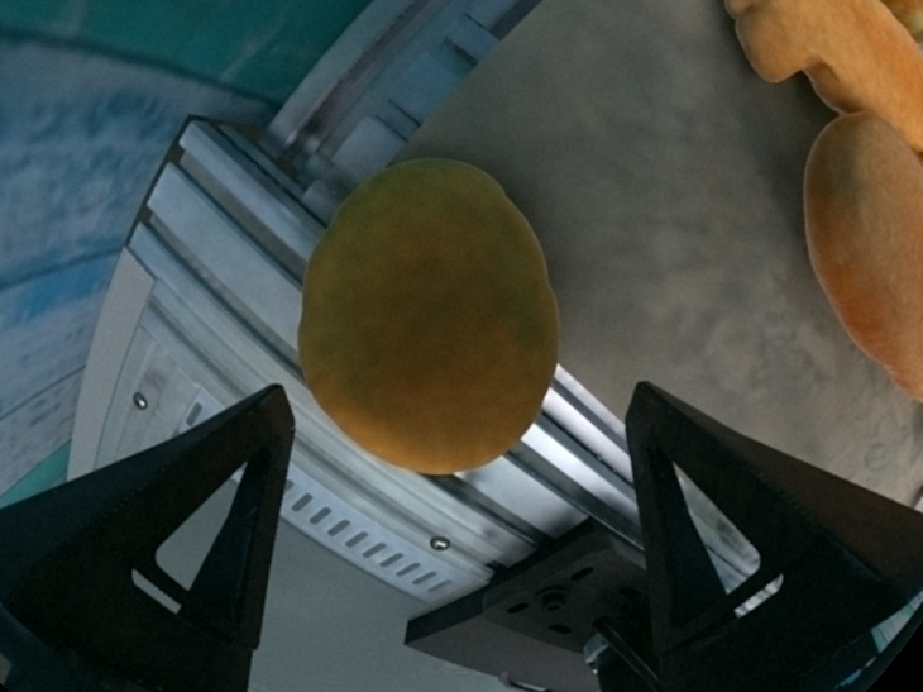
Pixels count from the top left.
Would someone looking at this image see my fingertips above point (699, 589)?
Yes.
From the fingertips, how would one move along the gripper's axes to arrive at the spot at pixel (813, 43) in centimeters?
10.7 cm to the right / 10.3 cm up / 3.0 cm forward.
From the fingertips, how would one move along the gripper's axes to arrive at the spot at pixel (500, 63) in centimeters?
1.1 cm to the right / 7.8 cm up / 6.2 cm forward.
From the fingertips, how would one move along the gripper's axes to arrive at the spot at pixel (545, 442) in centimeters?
3.5 cm to the right / 5.0 cm down / 3.2 cm forward.
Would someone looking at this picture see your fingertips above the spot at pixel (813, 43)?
No.
